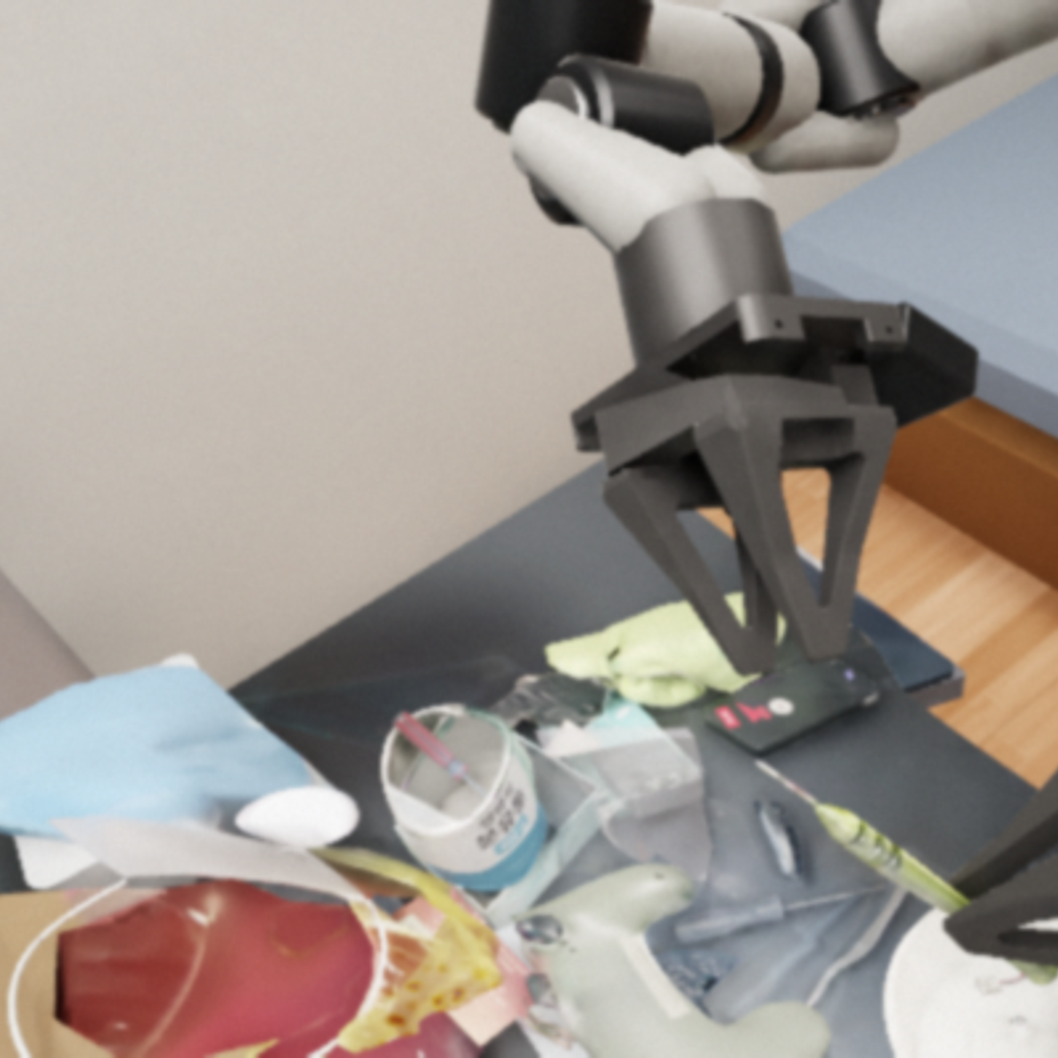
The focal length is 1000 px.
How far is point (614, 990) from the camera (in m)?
0.62
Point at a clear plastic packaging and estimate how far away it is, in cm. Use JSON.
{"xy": [646, 818], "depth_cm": 71.2}
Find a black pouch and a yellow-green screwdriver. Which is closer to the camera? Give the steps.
Black pouch: pixel (535, 702), depth: about 82.2 cm
Yellow-green screwdriver: pixel (903, 868), depth: about 30.0 cm
Depths: 30.0 < 82.2
Closer: yellow-green screwdriver
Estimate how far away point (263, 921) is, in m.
0.66
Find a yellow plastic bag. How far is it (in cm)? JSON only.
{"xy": [450, 966], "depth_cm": 57.4}
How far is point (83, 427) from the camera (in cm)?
145.2
